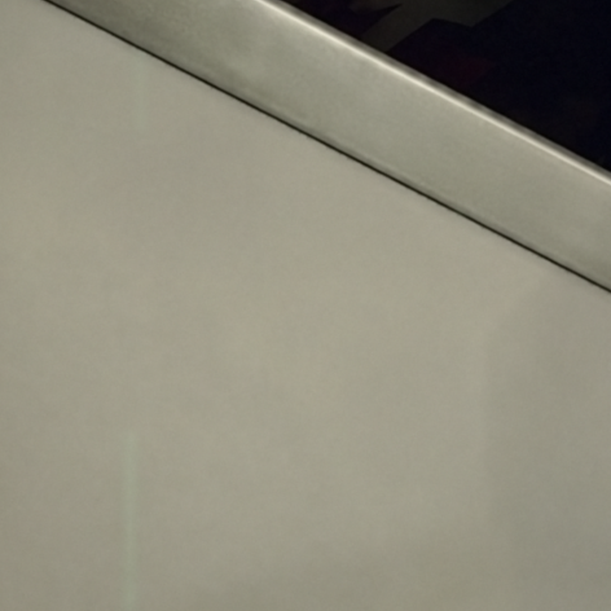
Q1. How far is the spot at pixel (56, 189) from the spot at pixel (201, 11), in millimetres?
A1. 39 millimetres

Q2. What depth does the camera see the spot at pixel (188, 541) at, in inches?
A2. 5.8 inches

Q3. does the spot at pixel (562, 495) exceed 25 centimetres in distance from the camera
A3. No

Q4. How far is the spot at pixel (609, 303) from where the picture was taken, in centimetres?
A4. 14.3 centimetres

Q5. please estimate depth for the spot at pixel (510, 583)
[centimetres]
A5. 14.2 centimetres

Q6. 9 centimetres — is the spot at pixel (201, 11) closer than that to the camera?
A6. No

